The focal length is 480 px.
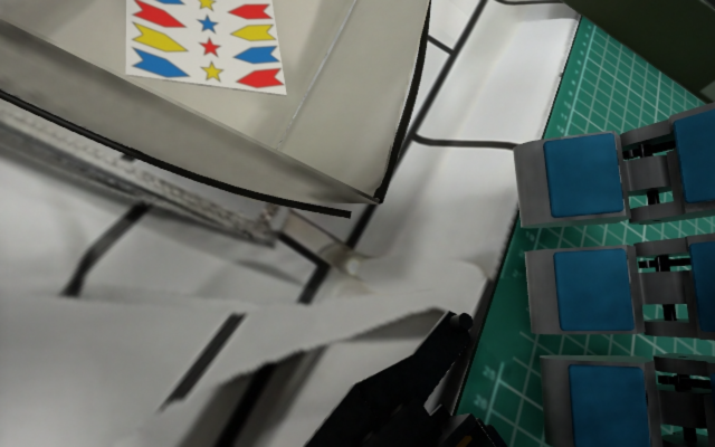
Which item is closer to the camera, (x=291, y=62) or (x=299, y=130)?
(x=299, y=130)

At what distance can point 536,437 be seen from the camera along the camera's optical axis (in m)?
0.15

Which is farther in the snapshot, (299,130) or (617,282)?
(299,130)

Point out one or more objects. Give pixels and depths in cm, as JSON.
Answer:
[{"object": "grey box", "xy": [351, 111], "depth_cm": 18.5}]

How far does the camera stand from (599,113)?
0.800 ft

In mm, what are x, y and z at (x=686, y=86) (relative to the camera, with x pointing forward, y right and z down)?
(292, 200, -83)

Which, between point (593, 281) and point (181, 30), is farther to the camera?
point (181, 30)

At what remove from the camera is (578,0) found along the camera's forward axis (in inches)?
10.98

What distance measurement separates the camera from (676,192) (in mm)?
128

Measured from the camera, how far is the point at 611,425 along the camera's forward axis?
12.8 centimetres

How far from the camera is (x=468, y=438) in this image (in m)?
0.13

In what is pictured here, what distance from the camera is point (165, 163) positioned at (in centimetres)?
14.3

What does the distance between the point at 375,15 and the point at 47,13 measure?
14.0 centimetres

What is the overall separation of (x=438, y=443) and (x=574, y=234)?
11.1 cm

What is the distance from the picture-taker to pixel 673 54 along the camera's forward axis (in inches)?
11.07

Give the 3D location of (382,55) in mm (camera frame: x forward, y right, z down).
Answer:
(202, 11, -71)

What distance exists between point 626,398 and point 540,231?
74 millimetres

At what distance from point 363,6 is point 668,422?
0.734 feet
